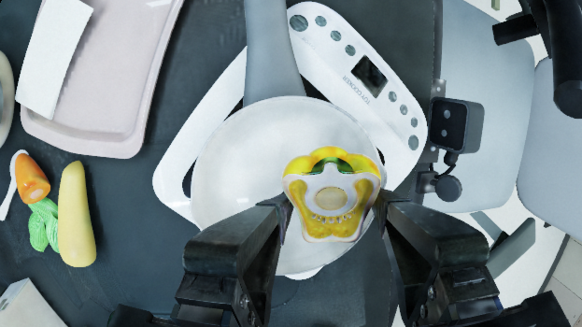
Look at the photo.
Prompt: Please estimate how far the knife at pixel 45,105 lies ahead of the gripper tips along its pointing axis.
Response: 0.017 meters

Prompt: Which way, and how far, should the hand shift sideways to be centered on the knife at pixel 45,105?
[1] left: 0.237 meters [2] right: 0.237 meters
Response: 1

